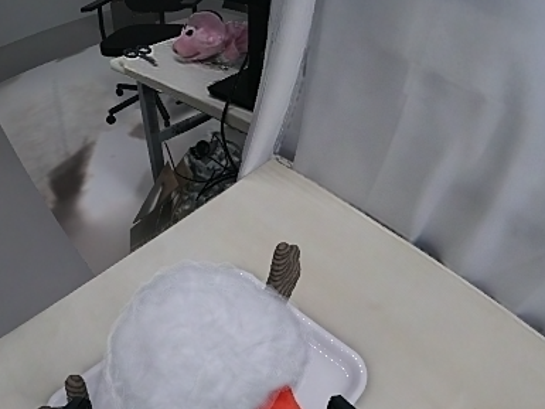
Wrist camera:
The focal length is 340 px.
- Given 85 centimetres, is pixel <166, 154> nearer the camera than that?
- No.
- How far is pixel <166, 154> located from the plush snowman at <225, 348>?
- 165.4 centimetres.
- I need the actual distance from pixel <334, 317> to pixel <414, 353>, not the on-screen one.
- 10.0 centimetres.
